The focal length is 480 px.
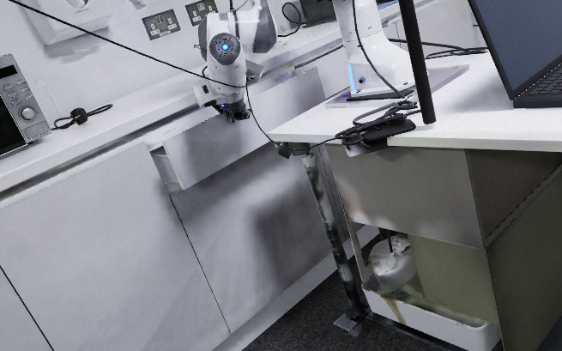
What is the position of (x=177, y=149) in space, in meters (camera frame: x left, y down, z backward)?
(0.276, -0.067, -1.298)

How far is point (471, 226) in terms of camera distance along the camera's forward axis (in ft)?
3.353

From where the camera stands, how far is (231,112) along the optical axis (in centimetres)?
130.7

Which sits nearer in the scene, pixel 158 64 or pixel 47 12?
pixel 47 12

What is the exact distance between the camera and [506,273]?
1.094 metres

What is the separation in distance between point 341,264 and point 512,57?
2.621ft

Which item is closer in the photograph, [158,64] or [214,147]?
[214,147]

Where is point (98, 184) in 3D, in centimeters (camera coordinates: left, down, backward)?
(48.0, 2.4, -128.4)

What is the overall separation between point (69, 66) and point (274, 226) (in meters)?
0.931

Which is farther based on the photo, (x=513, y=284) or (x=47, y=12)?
(x=47, y=12)

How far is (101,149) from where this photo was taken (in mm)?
1305

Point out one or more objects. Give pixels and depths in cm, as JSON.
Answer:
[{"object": "socket", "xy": [147, 21], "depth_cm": 193.6}, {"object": "cupboard door", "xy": [64, 248], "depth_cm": 124.0}]

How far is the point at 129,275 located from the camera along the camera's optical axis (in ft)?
4.445

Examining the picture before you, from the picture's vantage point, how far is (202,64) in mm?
2105

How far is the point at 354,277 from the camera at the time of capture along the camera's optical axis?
189.5cm

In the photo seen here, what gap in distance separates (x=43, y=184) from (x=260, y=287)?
2.529 feet

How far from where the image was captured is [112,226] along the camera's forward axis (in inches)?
51.79

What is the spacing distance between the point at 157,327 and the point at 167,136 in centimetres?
56.3
